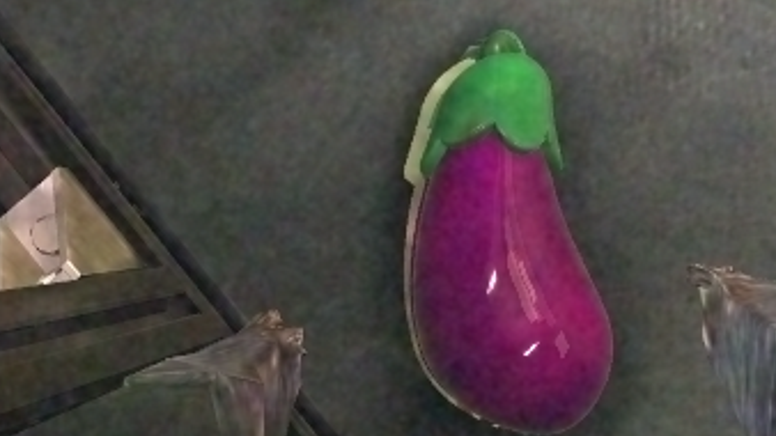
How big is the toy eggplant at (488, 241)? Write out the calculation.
Physical size ≈ 7.8 cm
Edge pixels: (446, 71), (536, 435)
Apparent size = √((536 − 446)² + (435 − 71)²) = 375 px
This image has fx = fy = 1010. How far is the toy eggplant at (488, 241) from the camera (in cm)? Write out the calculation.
Depth = focal length × physical size ÷ apparent size = 1010 × 7.8 ÷ 375 = 21.0 cm
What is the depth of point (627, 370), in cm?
22.6
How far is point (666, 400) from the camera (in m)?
0.226
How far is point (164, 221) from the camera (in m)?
0.230
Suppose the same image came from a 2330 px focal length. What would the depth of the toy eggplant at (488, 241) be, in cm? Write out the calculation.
Depth = focal length × physical size ÷ apparent size = 2330 × 7.8 ÷ 375 = 48.5 cm
